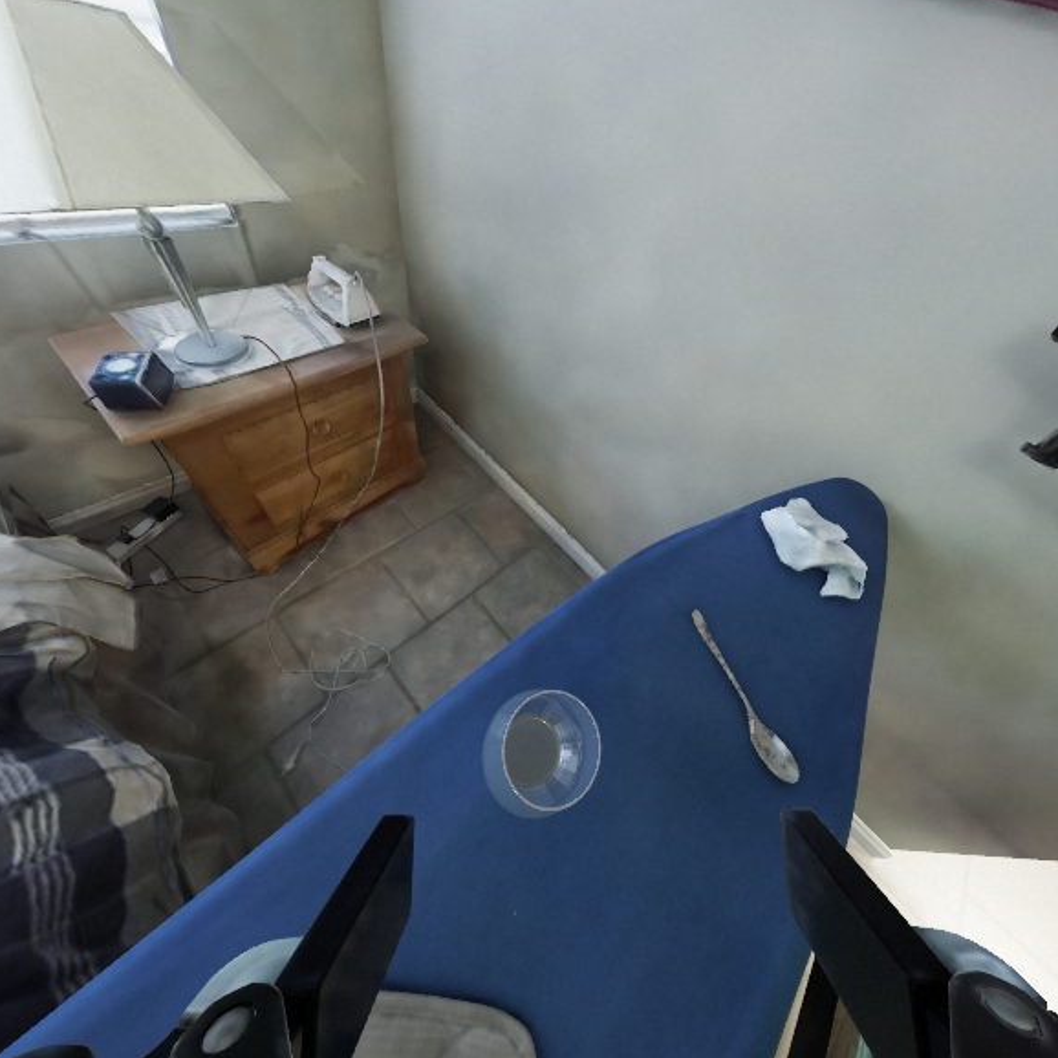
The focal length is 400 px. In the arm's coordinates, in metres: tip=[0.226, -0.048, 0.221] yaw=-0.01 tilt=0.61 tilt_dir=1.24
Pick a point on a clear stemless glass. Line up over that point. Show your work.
Clear stemless glass: at (537, 734)
Going straight down, the gripper lands at: (503, 818)
Offset right in the picture ≈ 0.023 m
Offset up in the picture ≈ 0.058 m
Picture right, in the arm's axes = (cos(yaw), sin(yaw)) = (cos(-0.01), sin(-0.01)) = (1.000, -0.010)
Picture up, in the arm's axes = (-sin(yaw), cos(yaw)) = (0.010, 1.000)
Move = offset right * picture right + offset up * picture up = 0.023 * (1.000, -0.010) + 0.058 * (0.010, 1.000) = (0.024, 0.058) m
New position = tip + move = (0.226, -0.048) + (0.024, 0.058) = (0.250, 0.010) m
Length of the move = sqrt(0.024^2 + 0.058^2) = 0.063 m
Lined up to begin with (within 0.02 m)? 0.063 >= 0.02, so no
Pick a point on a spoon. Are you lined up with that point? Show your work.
Spoon: at (771, 756)
Going straight down, the gripper lands at: (503, 818)
Offset right in the picture ≈ 0.261 m
Offset up in the picture ≈ 0.047 m
Picture right, in the arm's axes = (cos(yaw), sin(yaw)) = (cos(-0.01), sin(-0.01)) = (1.000, -0.010)
Picture up, in the arm's axes = (-sin(yaw), cos(yaw)) = (0.010, 1.000)
Move = offset right * picture right + offset up * picture up = 0.261 * (1.000, -0.010) + 0.047 * (0.010, 1.000) = (0.261, 0.044) m
New position = tip + move = (0.226, -0.048) + (0.261, 0.044) = (0.487, -0.004) m
Length of the move = sqrt(0.261^2 + 0.044^2) = 0.265 m
Lined up (within 0.02 m)? 0.265 >= 0.02, so no
